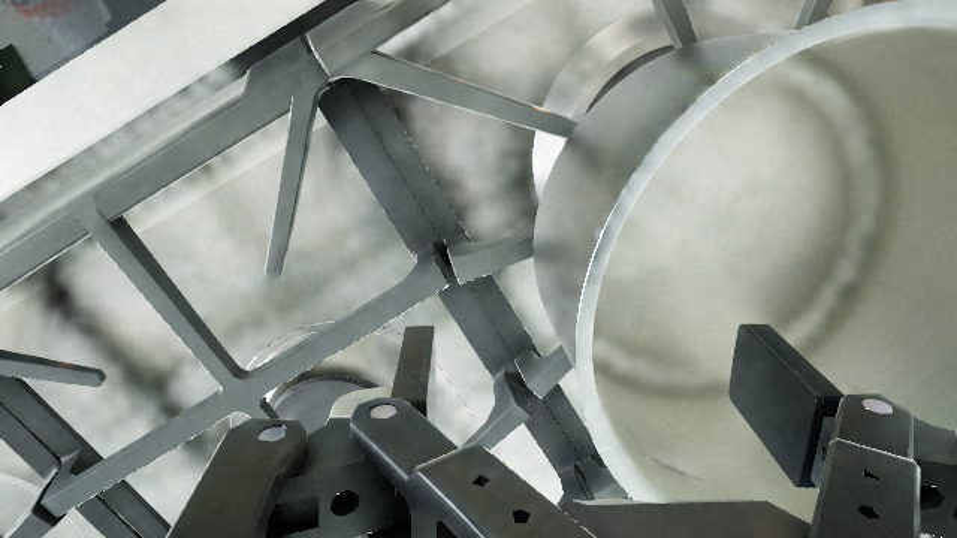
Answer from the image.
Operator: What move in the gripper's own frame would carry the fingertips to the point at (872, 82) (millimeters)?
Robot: 126 millimeters to the right, 61 millimeters up, 96 millimeters forward
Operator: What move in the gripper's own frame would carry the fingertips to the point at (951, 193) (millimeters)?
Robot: 153 millimeters to the right, 22 millimeters up, 79 millimeters forward
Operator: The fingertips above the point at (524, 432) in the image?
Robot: yes
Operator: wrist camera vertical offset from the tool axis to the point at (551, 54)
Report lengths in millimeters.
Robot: 70 millimeters up
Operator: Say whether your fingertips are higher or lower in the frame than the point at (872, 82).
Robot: lower
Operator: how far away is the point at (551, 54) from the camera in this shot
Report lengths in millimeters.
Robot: 324 millimeters
